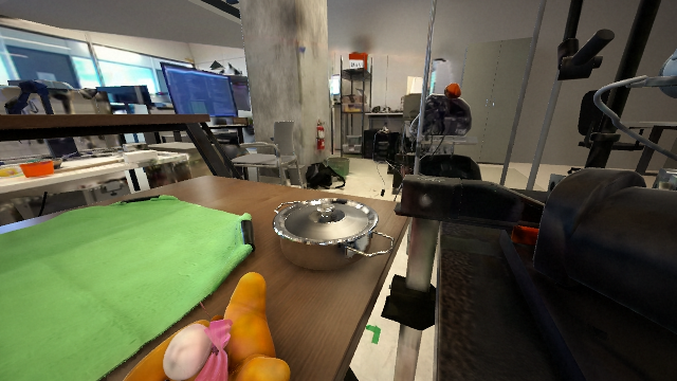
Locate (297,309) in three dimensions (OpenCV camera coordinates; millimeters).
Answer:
(-27, 80, 152)

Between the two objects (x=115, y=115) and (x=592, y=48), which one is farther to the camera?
(x=115, y=115)

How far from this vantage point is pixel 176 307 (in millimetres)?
152

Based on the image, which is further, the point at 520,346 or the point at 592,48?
the point at 592,48

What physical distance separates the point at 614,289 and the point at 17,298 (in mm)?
333

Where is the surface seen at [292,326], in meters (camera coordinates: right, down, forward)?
(-0.028, 0.084, 0.140)

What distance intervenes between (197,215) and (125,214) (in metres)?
0.10

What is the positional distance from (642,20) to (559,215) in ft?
0.88

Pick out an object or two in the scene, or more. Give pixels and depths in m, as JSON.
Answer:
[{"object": "grey cable", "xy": [661, 149], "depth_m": 0.191}, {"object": "pot", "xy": [346, 255], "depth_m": 0.186}]

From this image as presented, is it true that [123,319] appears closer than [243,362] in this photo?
No

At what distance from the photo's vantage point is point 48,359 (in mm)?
120

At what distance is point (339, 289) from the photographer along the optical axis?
0.17 metres

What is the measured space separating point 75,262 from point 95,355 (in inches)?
5.19

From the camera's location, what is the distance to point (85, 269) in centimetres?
19.1

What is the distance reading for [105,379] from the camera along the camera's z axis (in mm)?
113

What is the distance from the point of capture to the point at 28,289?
6.66 inches

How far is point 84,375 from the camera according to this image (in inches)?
4.45

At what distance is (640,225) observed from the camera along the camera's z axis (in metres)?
0.07
